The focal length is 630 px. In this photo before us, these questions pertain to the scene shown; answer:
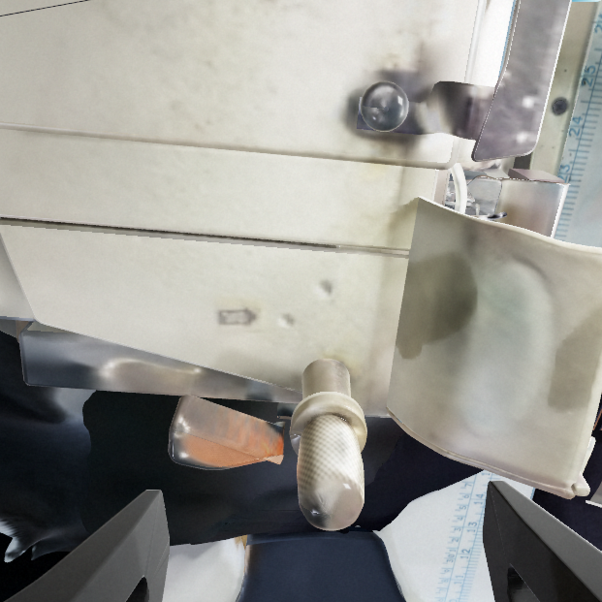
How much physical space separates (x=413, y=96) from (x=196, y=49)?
0.143 feet

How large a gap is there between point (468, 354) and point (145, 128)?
8.1 cm

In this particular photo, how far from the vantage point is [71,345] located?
0.504 feet

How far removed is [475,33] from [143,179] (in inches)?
2.88

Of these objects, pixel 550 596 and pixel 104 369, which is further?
pixel 104 369

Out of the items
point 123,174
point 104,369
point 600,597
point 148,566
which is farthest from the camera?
point 104,369

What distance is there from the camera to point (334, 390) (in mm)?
139

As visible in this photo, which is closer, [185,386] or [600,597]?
[600,597]

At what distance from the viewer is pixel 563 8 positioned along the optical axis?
108 mm

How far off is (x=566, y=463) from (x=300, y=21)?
0.104 metres

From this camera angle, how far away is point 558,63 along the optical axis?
1.017 feet

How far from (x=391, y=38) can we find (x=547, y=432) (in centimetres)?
8.5

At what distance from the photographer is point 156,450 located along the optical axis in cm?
25.0

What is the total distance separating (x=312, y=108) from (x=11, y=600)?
97 mm

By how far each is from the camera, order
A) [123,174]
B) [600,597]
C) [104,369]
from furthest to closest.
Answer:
[104,369], [123,174], [600,597]

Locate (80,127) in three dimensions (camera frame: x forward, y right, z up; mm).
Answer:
(128, -44, 35)

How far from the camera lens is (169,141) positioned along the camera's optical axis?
0.129 m

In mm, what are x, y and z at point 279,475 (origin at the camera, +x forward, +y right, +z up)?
(276, -9, -77)

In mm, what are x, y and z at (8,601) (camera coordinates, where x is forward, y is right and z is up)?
(76, -35, -36)

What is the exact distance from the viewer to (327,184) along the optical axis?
133 mm

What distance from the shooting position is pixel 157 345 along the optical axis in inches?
5.90

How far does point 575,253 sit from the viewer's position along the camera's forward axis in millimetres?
112

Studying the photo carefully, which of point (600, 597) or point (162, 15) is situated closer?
point (600, 597)
